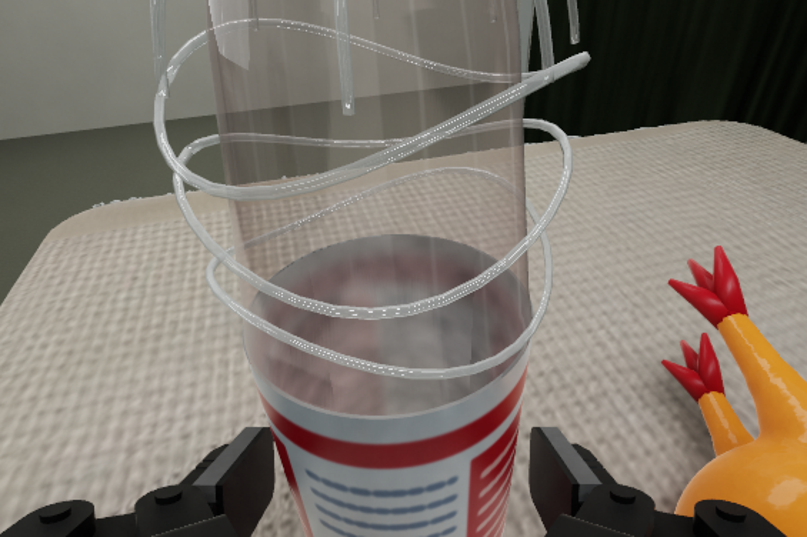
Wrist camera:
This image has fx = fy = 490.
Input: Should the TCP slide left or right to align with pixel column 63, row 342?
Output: left
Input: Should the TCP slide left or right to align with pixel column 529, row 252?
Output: right
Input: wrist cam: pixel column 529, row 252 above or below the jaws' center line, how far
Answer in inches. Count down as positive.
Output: -2.2
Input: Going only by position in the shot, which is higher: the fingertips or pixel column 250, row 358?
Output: pixel column 250, row 358
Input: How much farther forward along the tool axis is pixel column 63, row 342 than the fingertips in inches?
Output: 5.8
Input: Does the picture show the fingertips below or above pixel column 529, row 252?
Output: below
